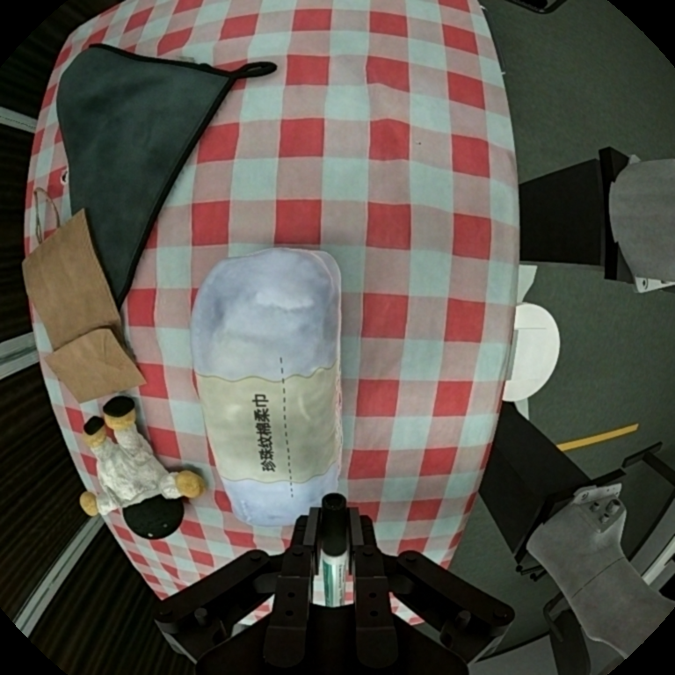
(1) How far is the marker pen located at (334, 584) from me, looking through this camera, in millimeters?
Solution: 155 mm
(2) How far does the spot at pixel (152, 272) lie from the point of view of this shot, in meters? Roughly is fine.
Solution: 0.25 m
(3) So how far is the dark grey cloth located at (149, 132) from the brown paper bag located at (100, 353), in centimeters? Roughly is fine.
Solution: 25 cm
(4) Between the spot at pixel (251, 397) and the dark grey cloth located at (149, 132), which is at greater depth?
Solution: the dark grey cloth located at (149, 132)
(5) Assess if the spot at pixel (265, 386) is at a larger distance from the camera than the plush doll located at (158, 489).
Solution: no
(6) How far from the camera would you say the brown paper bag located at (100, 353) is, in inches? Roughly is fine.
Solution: 10 in
